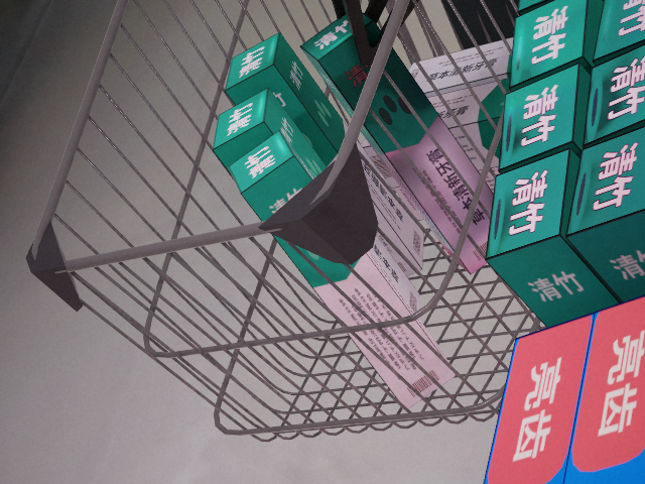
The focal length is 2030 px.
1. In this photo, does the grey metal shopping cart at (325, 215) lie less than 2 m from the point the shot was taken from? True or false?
True
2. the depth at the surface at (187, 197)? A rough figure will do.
About 1.6 m
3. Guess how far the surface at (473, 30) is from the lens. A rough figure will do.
About 1.8 m
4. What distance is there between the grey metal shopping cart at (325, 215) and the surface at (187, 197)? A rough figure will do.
About 0.3 m
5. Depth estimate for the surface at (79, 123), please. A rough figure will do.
About 1.5 m
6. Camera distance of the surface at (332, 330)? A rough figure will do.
About 1.4 m
